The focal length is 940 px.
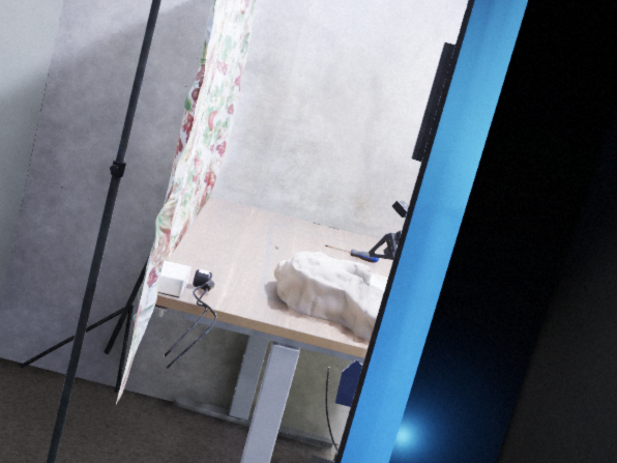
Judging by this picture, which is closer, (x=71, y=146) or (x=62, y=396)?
(x=62, y=396)

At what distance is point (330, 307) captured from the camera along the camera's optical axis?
7.681 ft

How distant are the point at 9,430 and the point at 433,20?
213.0 centimetres

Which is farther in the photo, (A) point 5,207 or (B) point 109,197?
(A) point 5,207

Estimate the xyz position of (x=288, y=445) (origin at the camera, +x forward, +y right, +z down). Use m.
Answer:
(3.704, -0.080, 0.850)

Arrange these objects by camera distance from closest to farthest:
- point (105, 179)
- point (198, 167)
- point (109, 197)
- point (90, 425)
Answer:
point (109, 197)
point (198, 167)
point (90, 425)
point (105, 179)

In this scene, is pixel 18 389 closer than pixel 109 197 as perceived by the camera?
No

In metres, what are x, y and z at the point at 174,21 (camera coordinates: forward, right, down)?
(3.543, -0.506, -0.793)

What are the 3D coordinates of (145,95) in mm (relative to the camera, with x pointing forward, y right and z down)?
(3595, -625, -520)

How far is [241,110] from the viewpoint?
360.0cm

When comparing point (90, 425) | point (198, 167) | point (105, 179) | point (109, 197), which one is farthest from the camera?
point (105, 179)

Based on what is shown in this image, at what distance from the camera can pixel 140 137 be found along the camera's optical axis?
11.889 ft

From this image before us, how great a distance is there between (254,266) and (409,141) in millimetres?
1144

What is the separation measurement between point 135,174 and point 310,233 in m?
0.752

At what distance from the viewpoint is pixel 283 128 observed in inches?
142.14

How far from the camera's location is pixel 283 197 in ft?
12.002

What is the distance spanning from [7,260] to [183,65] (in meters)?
1.047

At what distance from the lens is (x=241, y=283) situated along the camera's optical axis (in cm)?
249.8

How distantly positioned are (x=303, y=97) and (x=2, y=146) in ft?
3.880

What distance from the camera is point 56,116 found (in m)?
3.614

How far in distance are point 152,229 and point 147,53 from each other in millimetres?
1711

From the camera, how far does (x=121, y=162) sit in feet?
6.810

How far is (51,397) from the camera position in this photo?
11.713 ft
